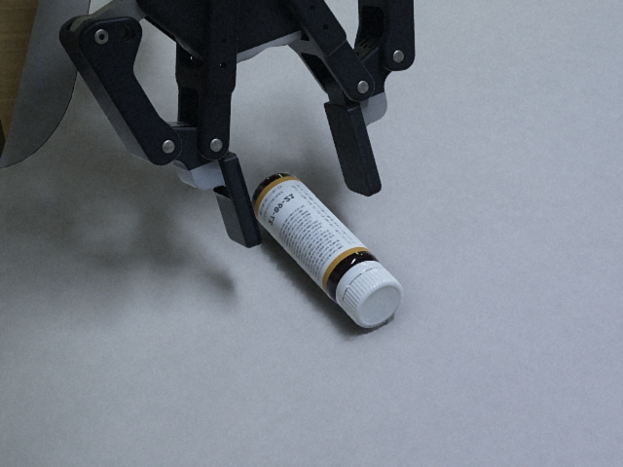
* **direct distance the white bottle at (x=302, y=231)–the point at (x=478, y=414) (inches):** 4.1
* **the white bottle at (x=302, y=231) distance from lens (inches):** 22.9
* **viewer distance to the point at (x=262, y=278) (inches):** 23.5
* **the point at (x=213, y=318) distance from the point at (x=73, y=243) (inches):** 3.0
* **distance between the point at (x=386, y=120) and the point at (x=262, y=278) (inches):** 4.5
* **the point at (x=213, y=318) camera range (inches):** 22.9
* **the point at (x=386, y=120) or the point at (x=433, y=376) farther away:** point at (x=386, y=120)
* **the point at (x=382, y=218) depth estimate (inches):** 24.4
